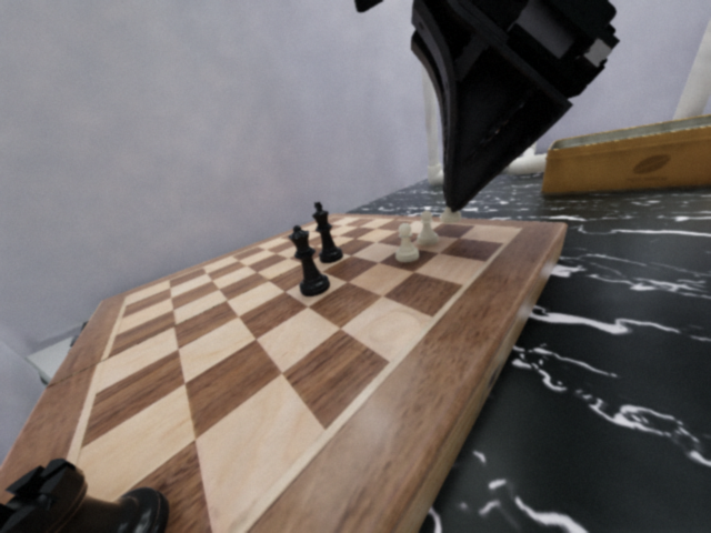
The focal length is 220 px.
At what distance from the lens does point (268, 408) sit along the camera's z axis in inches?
2.88

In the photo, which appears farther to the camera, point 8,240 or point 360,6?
point 8,240

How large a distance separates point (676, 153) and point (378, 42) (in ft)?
1.896

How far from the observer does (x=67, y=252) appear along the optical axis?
0.217m

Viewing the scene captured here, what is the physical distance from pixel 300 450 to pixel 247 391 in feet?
0.106

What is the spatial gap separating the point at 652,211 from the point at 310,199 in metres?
0.440

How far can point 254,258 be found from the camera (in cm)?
22.4

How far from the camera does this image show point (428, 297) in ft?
0.361

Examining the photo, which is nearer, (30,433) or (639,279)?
(30,433)

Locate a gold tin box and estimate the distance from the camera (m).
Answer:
(609,152), 0.252 m

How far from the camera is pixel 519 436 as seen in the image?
0.241ft

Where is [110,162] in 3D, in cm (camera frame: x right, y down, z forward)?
(-26.3, -11.2, 23.3)

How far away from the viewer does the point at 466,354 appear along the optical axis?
77 mm

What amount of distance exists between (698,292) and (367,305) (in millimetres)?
170

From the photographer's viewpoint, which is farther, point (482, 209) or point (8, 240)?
point (482, 209)

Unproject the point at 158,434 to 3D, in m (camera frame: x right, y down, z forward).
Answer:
(-0.065, 0.056, 0.072)

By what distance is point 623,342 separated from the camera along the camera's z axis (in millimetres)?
96

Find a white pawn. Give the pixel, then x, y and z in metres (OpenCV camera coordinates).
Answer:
(424, 237), at (0.053, -0.022, 0.166)

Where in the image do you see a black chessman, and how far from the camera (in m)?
[311,281], 0.130 m

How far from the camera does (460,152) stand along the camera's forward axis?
152 millimetres
